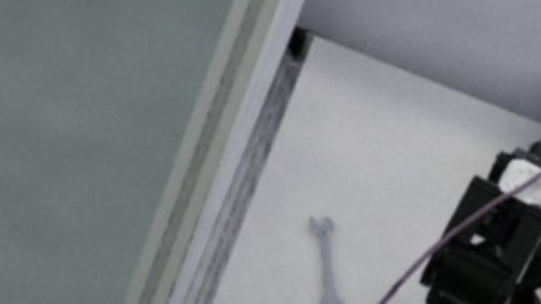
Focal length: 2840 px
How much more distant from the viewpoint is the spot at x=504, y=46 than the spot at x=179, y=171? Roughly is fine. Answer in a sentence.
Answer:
The spot at x=504, y=46 sits deeper in the scene than the spot at x=179, y=171, by 112 cm.
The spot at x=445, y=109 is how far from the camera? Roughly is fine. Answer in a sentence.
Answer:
Relative to the camera, the spot at x=445, y=109 sits at a depth of 376 cm.
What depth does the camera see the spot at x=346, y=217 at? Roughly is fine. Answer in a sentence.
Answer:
The estimated depth of the spot at x=346, y=217 from the camera is 354 cm.
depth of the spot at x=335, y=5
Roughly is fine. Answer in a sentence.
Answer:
From the lens, the spot at x=335, y=5 is about 379 cm away.
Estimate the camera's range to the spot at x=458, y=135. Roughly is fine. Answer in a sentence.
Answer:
Measured from the camera, the spot at x=458, y=135 is 373 cm away.
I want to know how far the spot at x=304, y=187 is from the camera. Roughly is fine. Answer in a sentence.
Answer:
The scene depth at the spot at x=304, y=187 is 356 cm.
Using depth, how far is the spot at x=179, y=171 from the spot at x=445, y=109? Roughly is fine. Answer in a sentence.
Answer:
A straight line from the spot at x=179, y=171 to the spot at x=445, y=109 would be 116 cm long.
